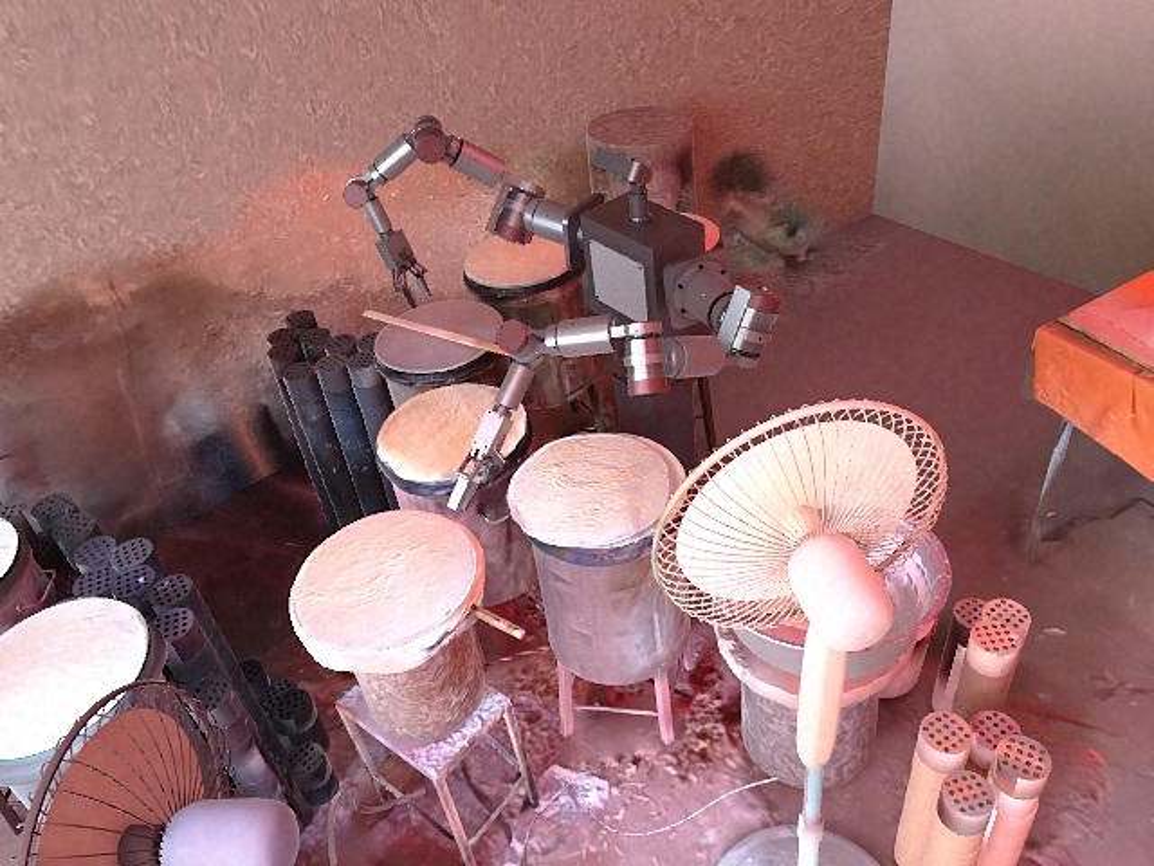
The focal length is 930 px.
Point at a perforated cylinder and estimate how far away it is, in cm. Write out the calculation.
Location: (956, 809)
Opposite edges: (956, 833), (974, 772)
Size in the image = √((974 − 956)² + (833 − 772)²) = 64 px
Physical size ≈ 12.4 cm
Depth = focal length × physical size ÷ size in the image = 930 × 12.4 ÷ 64 = 180.2 cm
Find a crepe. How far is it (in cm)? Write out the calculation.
Location: (401, 590)
Opposite edges: (299, 623), (468, 539)
Size in the image = √((468 − 299)² + (623 − 539)²) = 189 px
Physical size ≈ 37.8 cm
Depth = focal length × physical size ÷ size in the image = 930 × 37.8 ÷ 189 = 186.0 cm
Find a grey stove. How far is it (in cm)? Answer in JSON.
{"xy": [630, 643], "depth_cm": 221.7}
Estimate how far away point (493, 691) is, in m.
2.164
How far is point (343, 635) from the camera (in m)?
1.813
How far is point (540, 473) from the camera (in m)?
2.188
